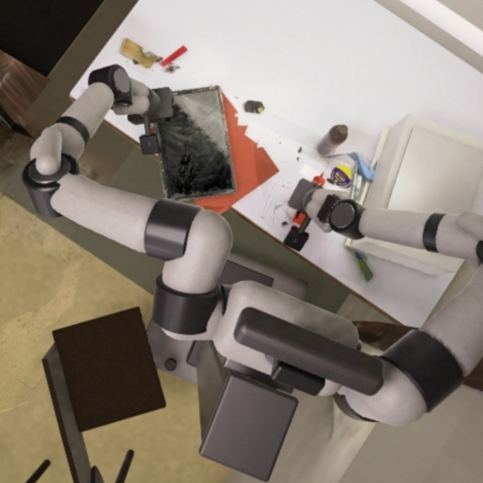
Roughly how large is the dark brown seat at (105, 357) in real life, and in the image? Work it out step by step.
Actual size ≈ 29.9 cm
Edge pixels: (95, 318), (123, 419)
Size in the image = √((123 - 95)² + (419 - 318)²) = 105 px
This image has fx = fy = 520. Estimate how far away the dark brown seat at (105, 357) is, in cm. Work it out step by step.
Distance from the camera = focal length × actual size / size in the image = 520 × 29.9 / 105 = 148.1 cm
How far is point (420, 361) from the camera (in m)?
0.634
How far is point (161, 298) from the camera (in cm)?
74.1
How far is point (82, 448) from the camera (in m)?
1.473
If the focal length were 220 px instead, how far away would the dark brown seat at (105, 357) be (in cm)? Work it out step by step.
Distance from the camera = focal length × actual size / size in the image = 220 × 29.9 / 105 = 62.6 cm
